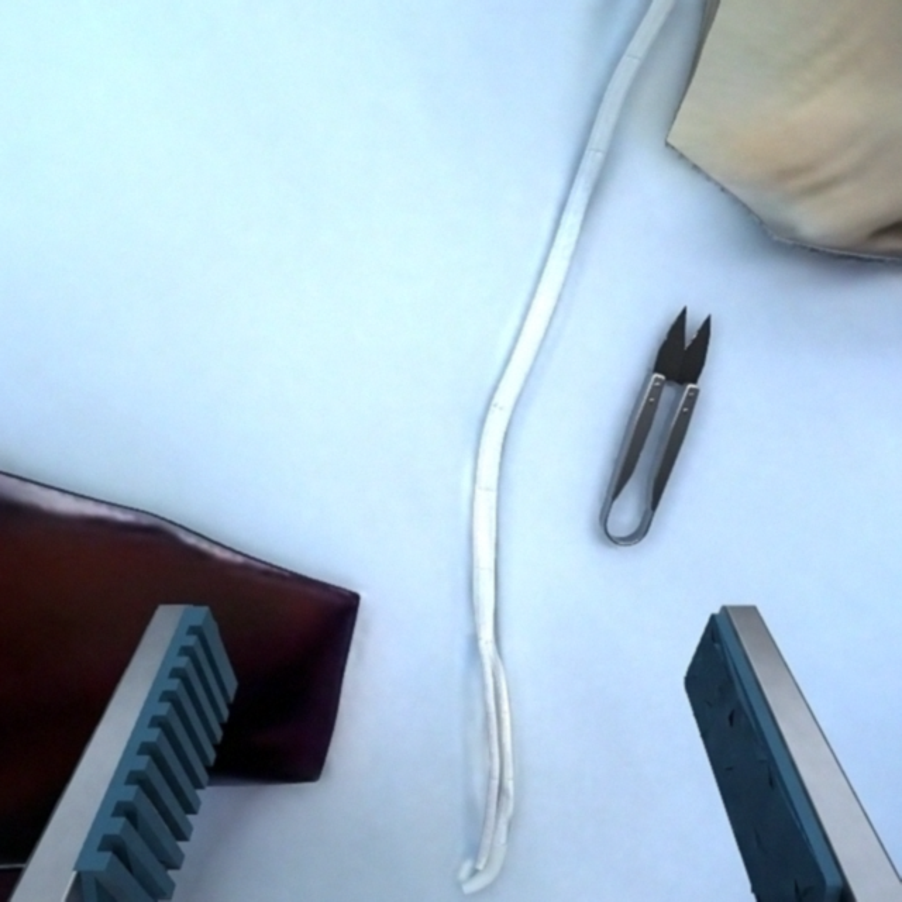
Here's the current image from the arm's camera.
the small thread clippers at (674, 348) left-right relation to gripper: Right.
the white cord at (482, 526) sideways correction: 0.5 inches to the right.
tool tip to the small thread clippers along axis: 6.4 inches.
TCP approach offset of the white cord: 5.0 inches.
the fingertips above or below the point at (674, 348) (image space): Below.
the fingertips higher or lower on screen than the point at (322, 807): Higher.
